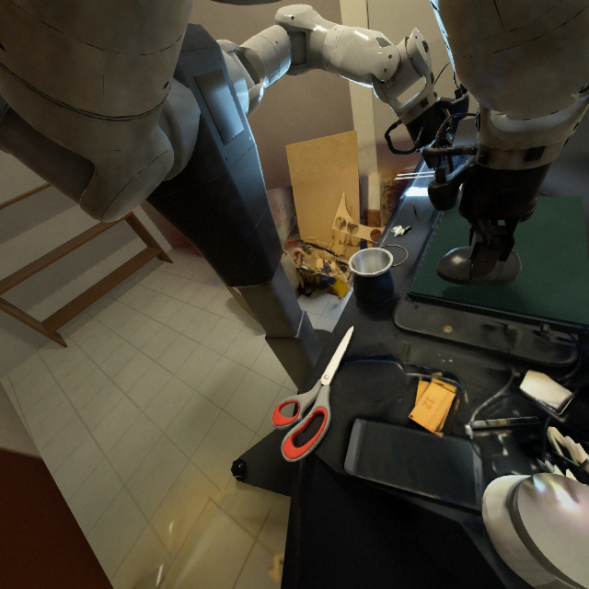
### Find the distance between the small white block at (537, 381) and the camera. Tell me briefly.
33.2 cm from the camera.

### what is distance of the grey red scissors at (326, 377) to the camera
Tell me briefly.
Somewhere near 42.3 cm.

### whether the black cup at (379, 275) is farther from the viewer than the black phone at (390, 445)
Yes.

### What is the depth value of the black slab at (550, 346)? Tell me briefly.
Approximately 35.1 cm.

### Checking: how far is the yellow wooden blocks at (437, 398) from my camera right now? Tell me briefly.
Maybe 35.1 cm.

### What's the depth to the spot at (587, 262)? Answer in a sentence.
The depth is 40.1 cm.

